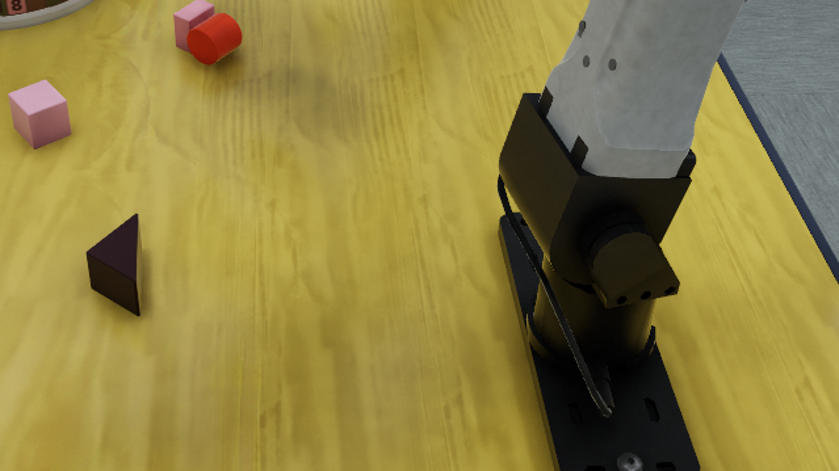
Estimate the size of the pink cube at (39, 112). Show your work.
Actual size ≈ 4.0 cm
Edge pixels: (29, 85), (51, 142)
Size in pixels = √((51 - 29)² + (142 - 85)²) = 61 px
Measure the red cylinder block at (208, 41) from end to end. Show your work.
Actual size ≈ 3.9 cm
Edge pixels: (191, 53), (237, 23)
Size in pixels = √((237 - 191)² + (53 - 23)²) = 55 px
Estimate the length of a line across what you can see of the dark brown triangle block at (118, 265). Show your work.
Actual size ≈ 2.9 cm
Edge pixels: (88, 265), (141, 265)
Size in pixels = 141 - 88 = 53 px
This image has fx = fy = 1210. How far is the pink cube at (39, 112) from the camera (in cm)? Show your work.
Distance = focal length · actual size / size in pixels = 1210 · 4.0 / 61 = 79.3 cm
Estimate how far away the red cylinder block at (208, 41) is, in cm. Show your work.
Distance = focal length · actual size / size in pixels = 1210 · 3.9 / 55 = 85.8 cm
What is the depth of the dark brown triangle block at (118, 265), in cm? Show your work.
Distance = focal length · actual size / size in pixels = 1210 · 2.9 / 53 = 66.2 cm
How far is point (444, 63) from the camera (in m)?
0.88
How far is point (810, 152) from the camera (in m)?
2.02
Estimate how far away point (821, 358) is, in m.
0.67
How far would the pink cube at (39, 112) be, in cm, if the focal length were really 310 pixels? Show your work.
Distance = focal length · actual size / size in pixels = 310 · 4.0 / 61 = 20.3 cm
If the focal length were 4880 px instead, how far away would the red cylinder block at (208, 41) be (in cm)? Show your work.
Distance = focal length · actual size / size in pixels = 4880 · 3.9 / 55 = 346.0 cm
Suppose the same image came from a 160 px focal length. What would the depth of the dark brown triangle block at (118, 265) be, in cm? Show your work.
Distance = focal length · actual size / size in pixels = 160 · 2.9 / 53 = 8.8 cm
